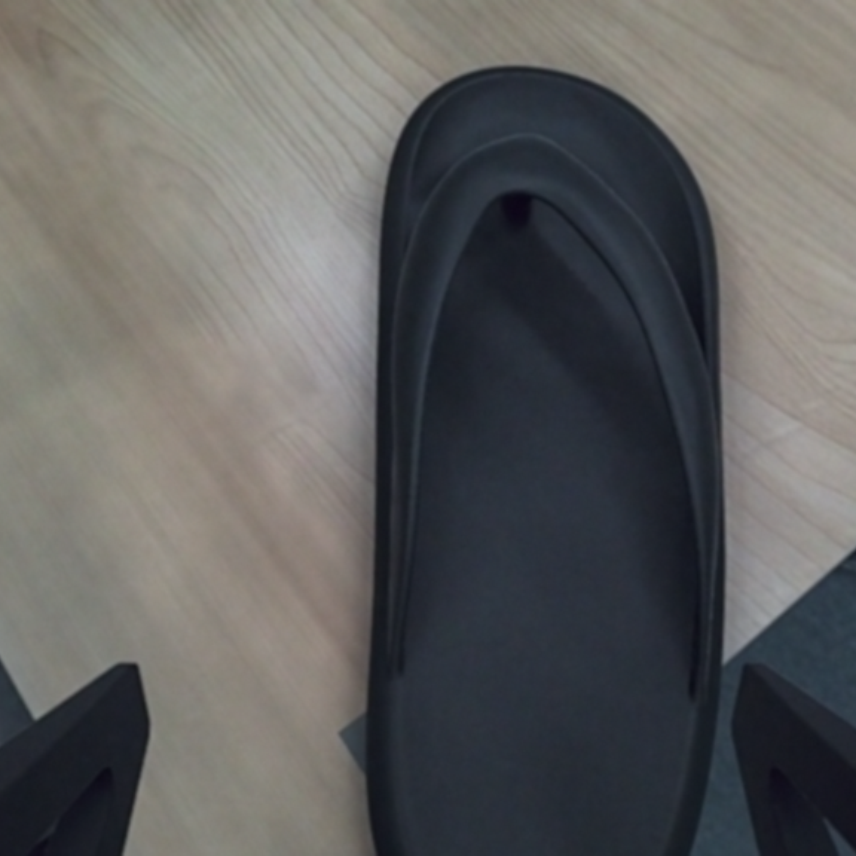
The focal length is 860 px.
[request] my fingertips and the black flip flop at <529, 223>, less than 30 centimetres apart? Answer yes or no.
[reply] yes
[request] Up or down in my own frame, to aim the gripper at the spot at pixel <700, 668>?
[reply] down
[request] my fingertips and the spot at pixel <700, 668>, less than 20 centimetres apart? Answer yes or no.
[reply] yes
